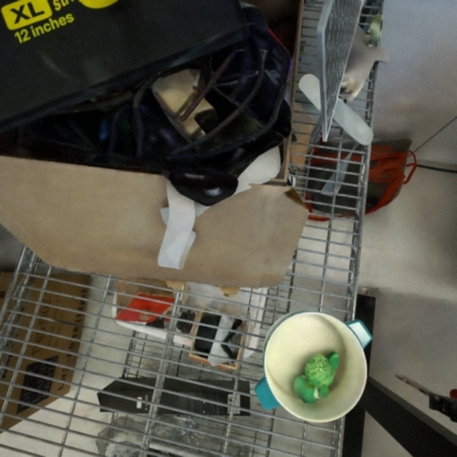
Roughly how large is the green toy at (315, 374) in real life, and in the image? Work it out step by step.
True size ≈ 6.4 cm
Opposite edges: (306, 402), (323, 354)
Apparent size = √((323 − 306)² + (402 − 354)²) = 51 px
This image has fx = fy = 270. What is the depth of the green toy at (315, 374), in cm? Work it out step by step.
Depth = focal length × true size / apparent size = 270 × 6.4 / 51 = 33.9 cm
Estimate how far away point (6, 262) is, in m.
1.127
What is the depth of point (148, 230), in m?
0.311
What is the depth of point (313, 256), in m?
1.126
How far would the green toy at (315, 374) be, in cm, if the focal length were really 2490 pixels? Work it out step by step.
Depth = focal length × true size / apparent size = 2490 × 6.4 / 51 = 312.5 cm
